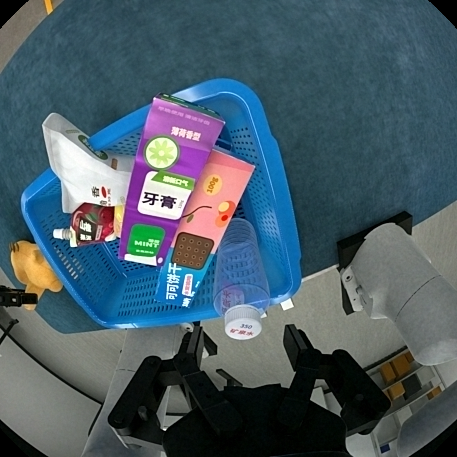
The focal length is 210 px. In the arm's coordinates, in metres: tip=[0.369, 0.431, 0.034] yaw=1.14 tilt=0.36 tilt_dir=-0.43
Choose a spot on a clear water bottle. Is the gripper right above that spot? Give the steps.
Clear water bottle: at (240, 283)
Spot straight below the gripper: (243, 327)
Error right in the image: about -0.002 m
Error up in the image: about 0.023 m
Image right, in the arm's axes = (cos(yaw), sin(yaw)) = (cos(1.14), sin(1.14)) = (0.418, 0.909)
Image up, in the arm's axes = (-sin(yaw), cos(yaw)) = (-0.909, 0.418)
Move = error right * image right + error up * image up = -0.002 * (0.418, 0.909) + 0.023 * (-0.909, 0.418) = (-0.022, 0.008) m
Goal = tip + move = (0.369, 0.431) + (-0.022, 0.008) = (0.347, 0.439) m
Distance to move = sqrt((-0.022)^2 + 0.008^2) = 0.023 m
Lined up (within 0.02 m)? 0.023 >= 0.02, so no
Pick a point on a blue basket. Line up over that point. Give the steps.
Blue basket: at (39, 203)
Spot straight below the gripper: (243, 327)
Error right in the image: about -0.293 m
Error up in the image: about 0.083 m
Image right, in the arm's axes = (cos(yaw), sin(yaw)) = (cos(1.14), sin(1.14)) = (0.418, 0.909)
Image up, in the arm's axes = (-sin(yaw), cos(yaw)) = (-0.909, 0.418)
Move = error right * image right + error up * image up = -0.293 * (0.418, 0.909) + 0.083 * (-0.909, 0.418) = (-0.198, -0.232) m
Goal = tip + move = (0.369, 0.431) + (-0.198, -0.232) = (0.171, 0.199) m
Distance to move = sqrt((-0.198)^2 + (-0.232)^2) = 0.305 m
Lined up before moving (within 0.02 m)? 0.305 >= 0.02, so no
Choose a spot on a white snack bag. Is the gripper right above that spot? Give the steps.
White snack bag: at (86, 164)
Spot straight below the gripper: (243, 327)
Error right in the image: about -0.148 m
Error up in the image: about 0.131 m
Image right, in the arm's axes = (cos(yaw), sin(yaw)) = (cos(1.14), sin(1.14)) = (0.418, 0.909)
Image up, in the arm's axes = (-sin(yaw), cos(yaw)) = (-0.909, 0.418)
Move = error right * image right + error up * image up = -0.148 * (0.418, 0.909) + 0.131 * (-0.909, 0.418) = (-0.181, -0.080) m
Goal = tip + move = (0.369, 0.431) + (-0.181, -0.080) = (0.188, 0.351) m
Distance to move = sqrt((-0.181)^2 + (-0.080)^2) = 0.198 m
Lined up (within 0.02 m)? 0.198 >= 0.02, so no
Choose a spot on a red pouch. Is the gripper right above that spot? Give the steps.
Red pouch: at (95, 218)
Spot straight below the gripper: (243, 327)
Error right in the image: about -0.182 m
Error up in the image: about 0.056 m
Image right, in the arm's axes = (cos(yaw), sin(yaw)) = (cos(1.14), sin(1.14)) = (0.418, 0.909)
Image up, in the arm's axes = (-sin(yaw), cos(yaw)) = (-0.909, 0.418)
Move = error right * image right + error up * image up = -0.182 * (0.418, 0.909) + 0.056 * (-0.909, 0.418) = (-0.127, -0.142) m
Goal = tip + move = (0.369, 0.431) + (-0.127, -0.142) = (0.242, 0.289) m
Distance to move = sqrt((-0.127)^2 + (-0.142)^2) = 0.191 m
Lined up (within 0.02 m)? 0.191 >= 0.02, so no
